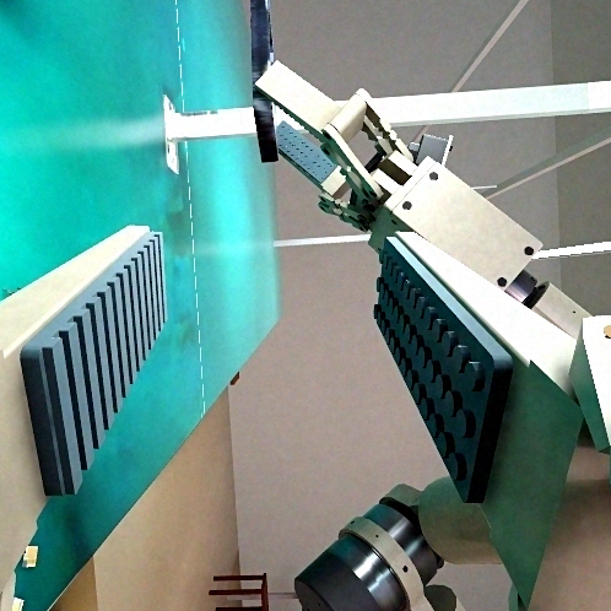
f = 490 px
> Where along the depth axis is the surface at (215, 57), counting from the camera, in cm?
112.0 cm.
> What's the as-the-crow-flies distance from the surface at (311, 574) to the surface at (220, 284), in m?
0.678 m.
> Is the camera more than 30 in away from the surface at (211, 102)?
Yep.
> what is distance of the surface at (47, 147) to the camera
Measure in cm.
34.3 cm.
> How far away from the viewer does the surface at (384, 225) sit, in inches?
12.0 in.
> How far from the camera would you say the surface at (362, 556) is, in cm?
42.2 cm.
